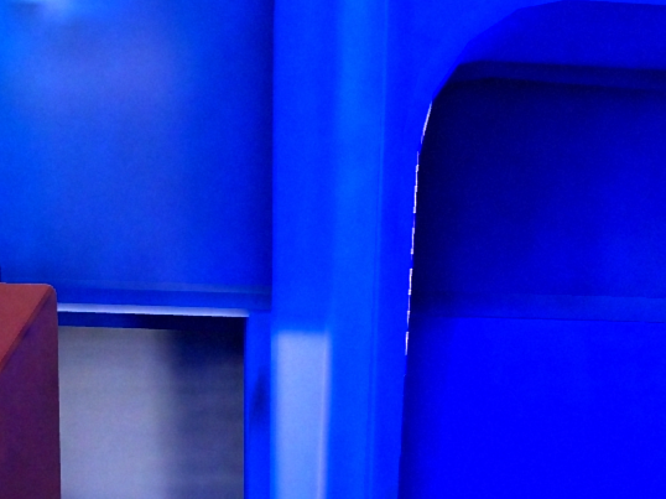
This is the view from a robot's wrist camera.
**Question:** whether the point at (405, 222) is farther from the viewer than the point at (172, 24)
(Y/N)
**Answer:** N

**Question:** At what distance from the camera does the point at (50, 268) appear? (Unit: inches) Just the number.
**Answer:** 3.6

**Question:** Judging from the image, how far is the point at (21, 224) from the point at (72, 27)? (Unit: inches) Just the number.
**Answer:** 0.5

